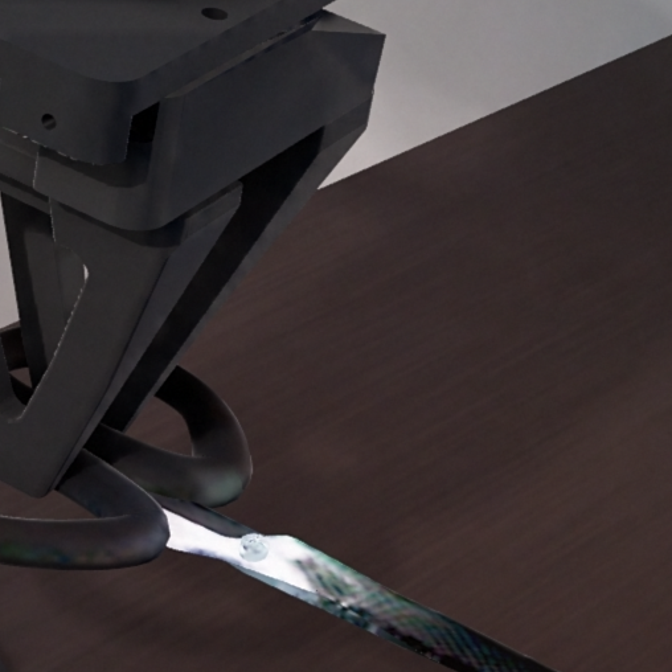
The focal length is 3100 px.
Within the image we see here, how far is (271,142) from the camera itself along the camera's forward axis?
0.470 meters

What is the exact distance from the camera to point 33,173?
1.505 ft

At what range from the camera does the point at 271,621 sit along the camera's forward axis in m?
0.591

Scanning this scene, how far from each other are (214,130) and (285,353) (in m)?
0.226

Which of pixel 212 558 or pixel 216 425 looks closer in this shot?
pixel 216 425

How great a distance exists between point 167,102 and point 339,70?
0.057 meters

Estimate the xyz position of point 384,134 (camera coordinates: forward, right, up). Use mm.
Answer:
(1318, 20, 86)

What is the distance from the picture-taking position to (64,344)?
19.09 inches

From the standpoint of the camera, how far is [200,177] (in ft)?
1.488

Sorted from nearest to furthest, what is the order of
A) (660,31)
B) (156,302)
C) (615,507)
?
(156,302)
(615,507)
(660,31)

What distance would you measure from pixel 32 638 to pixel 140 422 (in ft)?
0.261

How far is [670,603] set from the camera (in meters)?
0.619

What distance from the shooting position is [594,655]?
600mm

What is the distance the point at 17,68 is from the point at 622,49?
2.678 ft

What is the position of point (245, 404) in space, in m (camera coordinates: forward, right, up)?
(0.655, -0.019, -0.014)

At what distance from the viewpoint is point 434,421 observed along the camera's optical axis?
66.2cm
